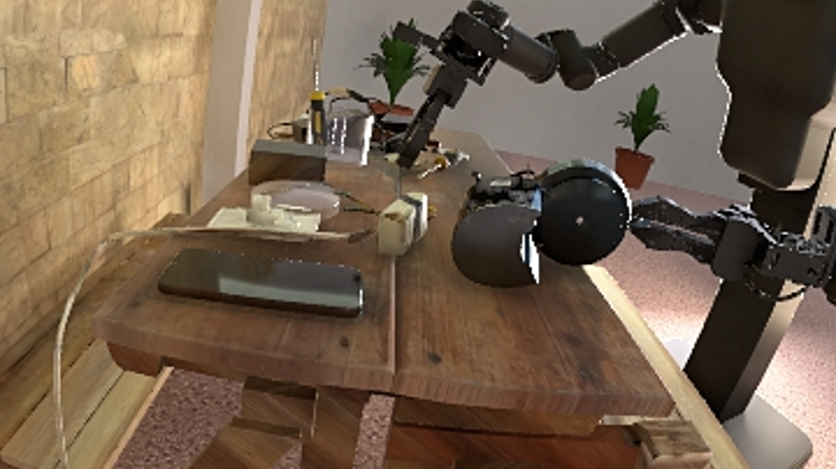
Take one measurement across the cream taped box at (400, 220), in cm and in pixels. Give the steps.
Real span ≈ 6.1 cm
Opposite edges: (400, 197), (400, 254)
Span in the image = 254 - 197 = 57 px
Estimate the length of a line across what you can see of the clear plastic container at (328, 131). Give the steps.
Real span ≈ 10.6 cm
Opposite edges: (306, 131), (369, 141)
Span in the image = sqrt((369 - 306)^2 + (141 - 131)^2) = 64 px
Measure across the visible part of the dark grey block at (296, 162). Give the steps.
Real span ≈ 10.8 cm
Opposite edges: (248, 162), (326, 162)
Span in the image = 326 - 248 = 78 px
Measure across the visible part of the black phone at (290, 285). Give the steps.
Real span ≈ 17.3 cm
Opposite edges: (165, 270), (361, 294)
Span in the image = sqrt((361 - 165)^2 + (294 - 270)^2) = 197 px
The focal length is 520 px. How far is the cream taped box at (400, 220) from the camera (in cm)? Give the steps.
Depth = focal length * real span / span in the image = 520 * 6.1 / 57 = 55.6 cm
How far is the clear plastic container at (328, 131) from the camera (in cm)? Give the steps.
Depth = focal length * real span / span in the image = 520 * 10.6 / 64 = 86.1 cm
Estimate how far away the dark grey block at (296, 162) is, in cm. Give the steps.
Depth = focal length * real span / span in the image = 520 * 10.8 / 78 = 72.0 cm
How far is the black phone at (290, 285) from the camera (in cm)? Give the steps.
Depth = focal length * real span / span in the image = 520 * 17.3 / 197 = 45.7 cm
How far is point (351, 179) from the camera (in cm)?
79.1
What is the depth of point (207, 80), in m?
1.968
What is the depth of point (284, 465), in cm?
114.2
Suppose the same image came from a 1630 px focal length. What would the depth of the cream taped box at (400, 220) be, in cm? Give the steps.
Depth = focal length * real span / span in the image = 1630 * 6.1 / 57 = 174.4 cm
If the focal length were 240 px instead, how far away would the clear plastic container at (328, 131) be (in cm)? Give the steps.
Depth = focal length * real span / span in the image = 240 * 10.6 / 64 = 39.8 cm
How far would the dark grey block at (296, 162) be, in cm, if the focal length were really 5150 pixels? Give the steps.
Depth = focal length * real span / span in the image = 5150 * 10.8 / 78 = 713.1 cm
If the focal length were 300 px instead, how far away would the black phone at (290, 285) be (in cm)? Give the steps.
Depth = focal length * real span / span in the image = 300 * 17.3 / 197 = 26.3 cm
